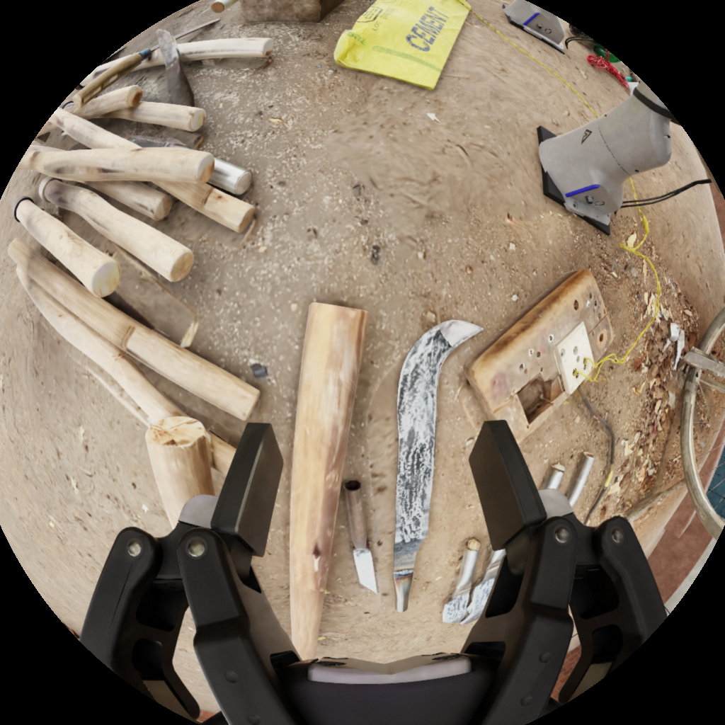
The gripper needs to line up with the wooden socket board at <522, 385>; what side-to-side move does that take? (Unit: centimetres)
=> right 22.0
Can you tell how far the wooden stick at <240, 209> is from the camera? (Unit: centimetres) Number only.
=> 25.7
Do we move right or left to line up with the long wooden pole at <310, 543>?
=> left
Tell me how much farther the gripper must advance to line up with the long wooden pole at <310, 543>. (Unit: centimetres) Number only.
=> 5.6
Which way should I jog the tool to line it up with the metal machete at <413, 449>, left or right?
=> right
Give the horizontal offset in the image from the fingertips to the wooden stick at <240, 209>. (Unit: centimetres)
=> left 14.4
